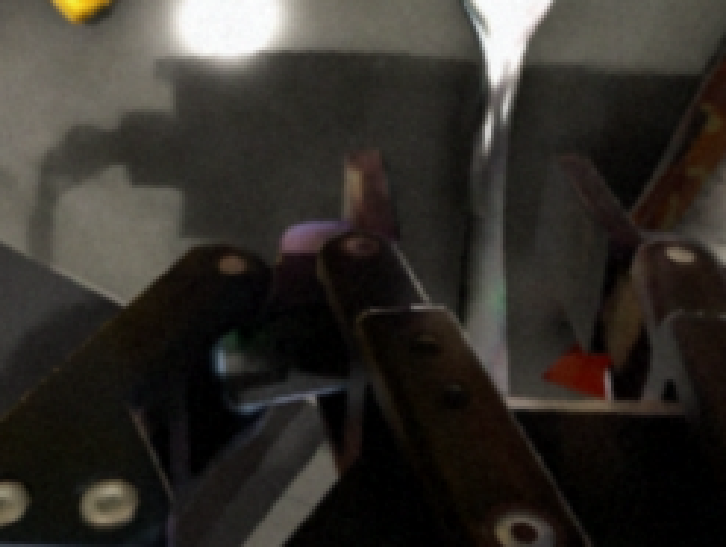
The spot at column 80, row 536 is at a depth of 7.9 cm.
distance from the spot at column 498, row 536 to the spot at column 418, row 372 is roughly 2.2 cm
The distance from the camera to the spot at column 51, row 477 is 8.4 cm.
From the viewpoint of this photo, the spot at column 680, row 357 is 10.5 cm away.
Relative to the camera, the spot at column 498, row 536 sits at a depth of 7.7 cm.
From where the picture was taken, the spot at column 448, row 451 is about 8.5 cm away.
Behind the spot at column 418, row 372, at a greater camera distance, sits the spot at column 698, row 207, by 7.9 cm.
